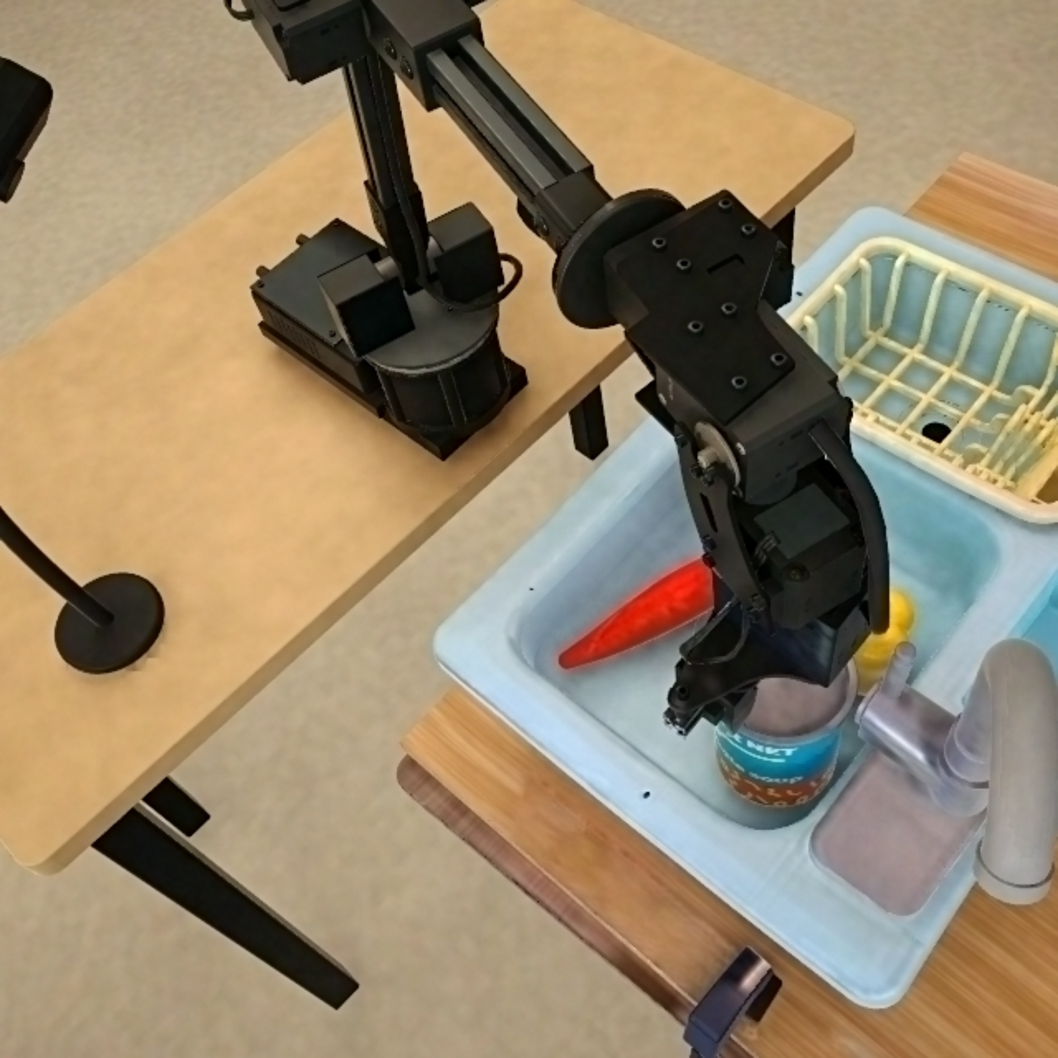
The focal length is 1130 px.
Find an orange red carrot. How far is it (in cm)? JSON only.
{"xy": [643, 619], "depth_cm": 59.6}
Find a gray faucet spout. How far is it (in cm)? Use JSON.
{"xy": [1009, 716], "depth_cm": 34.2}
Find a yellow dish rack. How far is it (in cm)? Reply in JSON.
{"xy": [1042, 473], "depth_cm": 57.1}
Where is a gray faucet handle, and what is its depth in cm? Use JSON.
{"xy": [891, 685], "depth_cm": 45.5}
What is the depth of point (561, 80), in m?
0.98
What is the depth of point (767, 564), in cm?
33.6
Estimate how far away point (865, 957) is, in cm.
45.9
